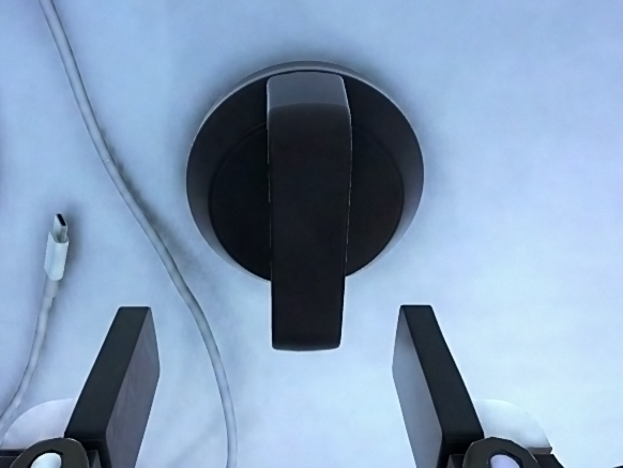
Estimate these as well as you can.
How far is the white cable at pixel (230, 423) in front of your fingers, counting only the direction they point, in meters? 0.033
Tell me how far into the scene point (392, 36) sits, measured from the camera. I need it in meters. 0.157
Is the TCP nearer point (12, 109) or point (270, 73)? point (270, 73)
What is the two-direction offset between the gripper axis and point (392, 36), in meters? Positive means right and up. (0.035, 0.061)
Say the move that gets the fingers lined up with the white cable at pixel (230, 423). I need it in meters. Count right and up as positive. (-0.017, -0.072)
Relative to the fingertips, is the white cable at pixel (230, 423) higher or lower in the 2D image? lower
